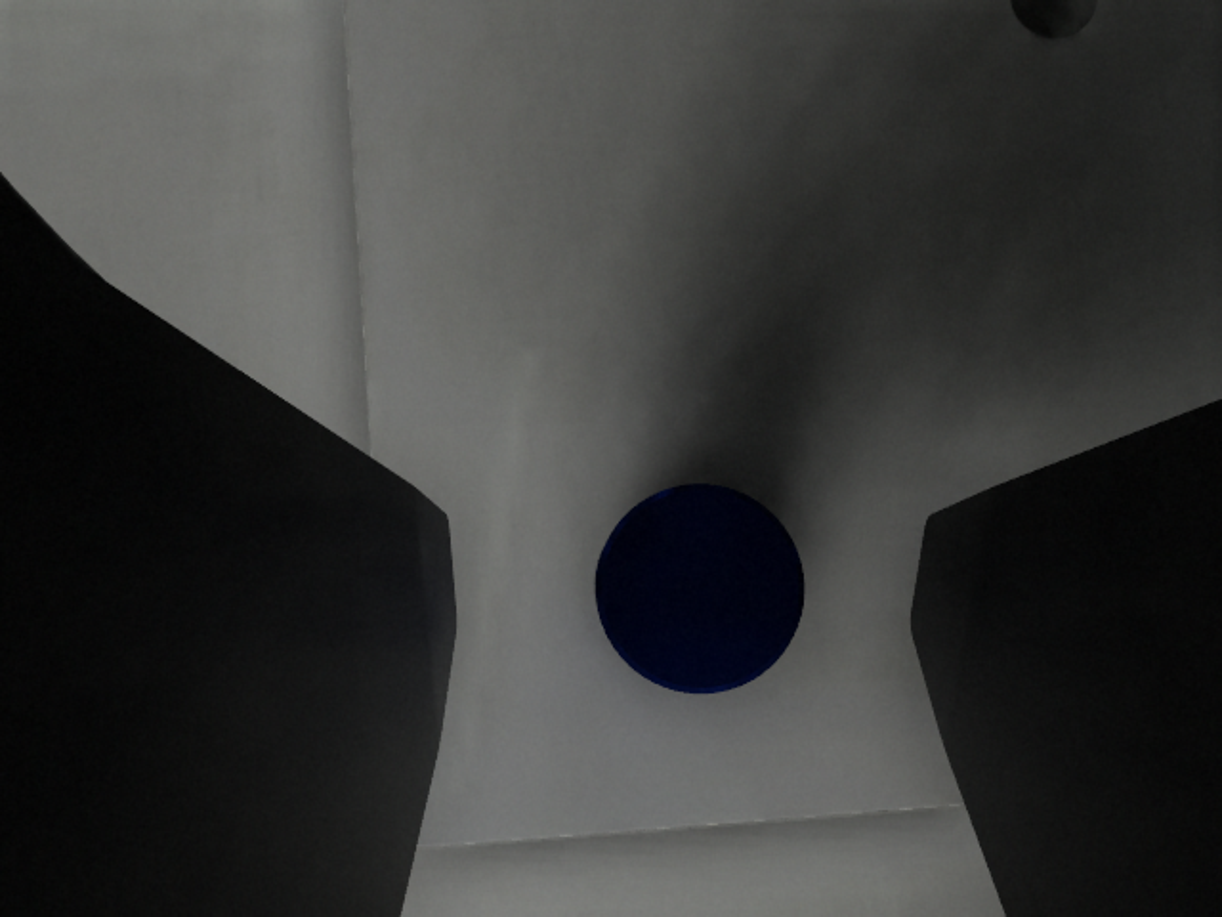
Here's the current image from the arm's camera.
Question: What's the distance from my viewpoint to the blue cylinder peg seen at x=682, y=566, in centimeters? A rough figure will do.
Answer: 10

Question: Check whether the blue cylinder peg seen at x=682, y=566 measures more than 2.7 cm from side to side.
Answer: No.

